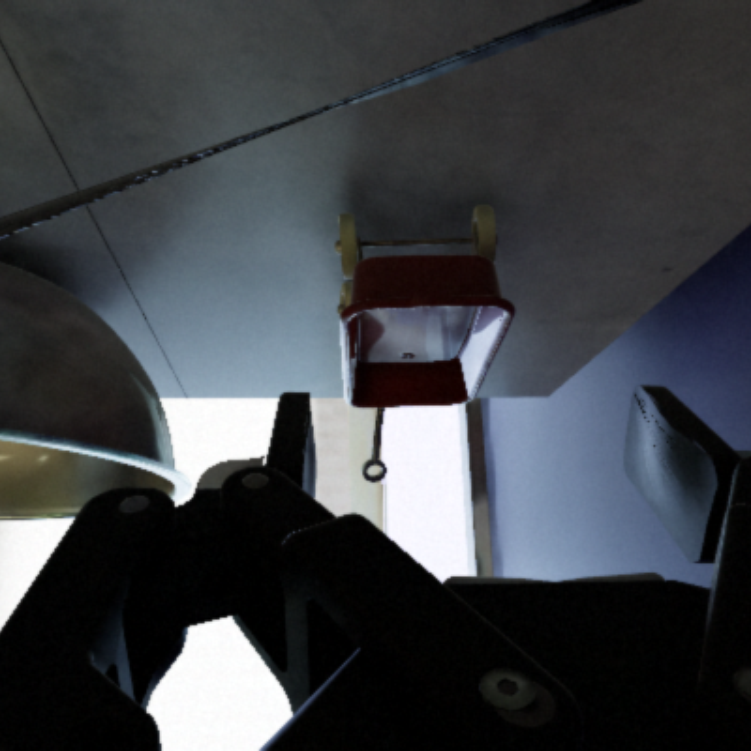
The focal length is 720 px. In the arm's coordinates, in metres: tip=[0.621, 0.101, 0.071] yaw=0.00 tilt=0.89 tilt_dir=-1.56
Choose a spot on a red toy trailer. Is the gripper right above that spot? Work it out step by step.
Red toy trailer: at (419, 344)
Going straight down, the gripper lands at: (442, 130)
Error right in the image ~ 0.002 m
Error up in the image ~ -0.095 m
Image right, in the arm's axes = (cos(yaw), sin(yaw)) = (cos(0.00), sin(0.00)) = (1.000, 0.000)
Image up, in the arm's axes = (-sin(yaw), cos(yaw)) = (0.000, 1.000)
Move = error right * image right + error up * image up = 0.002 * (1.000, 0.000) + (-0.095) * (0.000, 1.000) = (0.002, -0.095) m
Goal = tip + move = (0.621, 0.101) + (0.002, -0.095) = (0.623, 0.006) m
Length of the move = sqrt(0.002**2 + (-0.095)**2) = 0.095 m
Lined up (within 0.02 m)? 0.095 >= 0.02, so no
